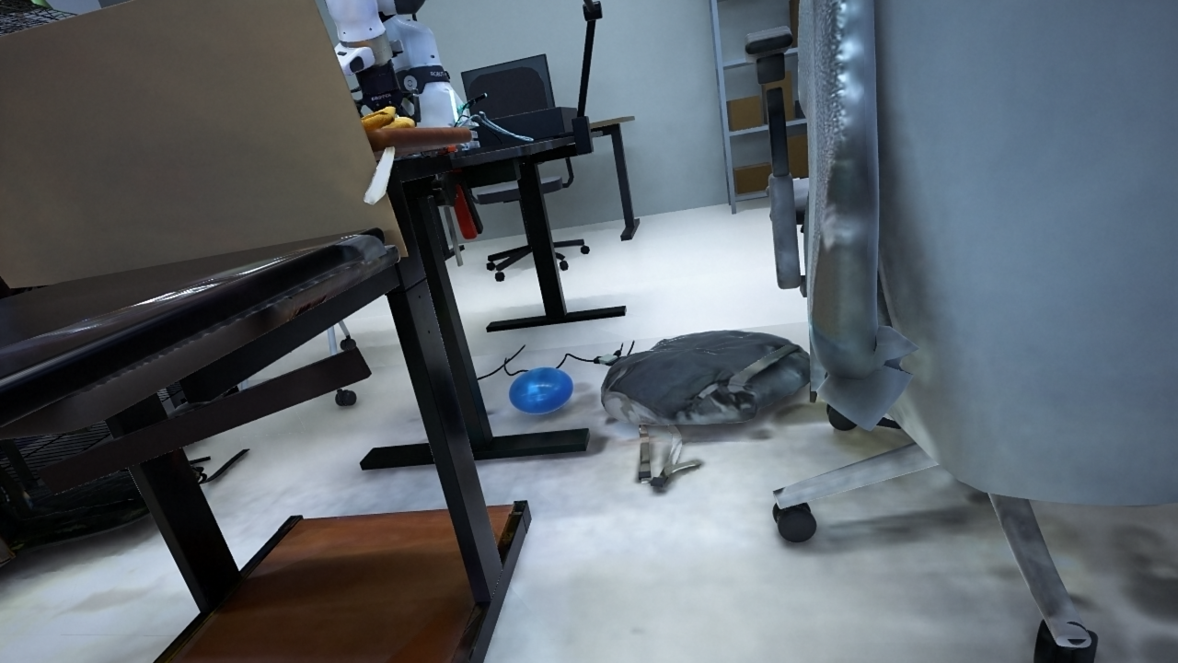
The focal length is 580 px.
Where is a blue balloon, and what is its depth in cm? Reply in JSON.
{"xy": [548, 391], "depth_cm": 152.4}
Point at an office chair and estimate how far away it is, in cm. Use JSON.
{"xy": [1020, 529], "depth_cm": 76.3}
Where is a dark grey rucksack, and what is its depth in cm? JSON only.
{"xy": [670, 390], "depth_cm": 134.7}
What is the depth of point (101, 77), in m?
0.62
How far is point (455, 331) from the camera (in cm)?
130.3
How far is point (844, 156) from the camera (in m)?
0.51
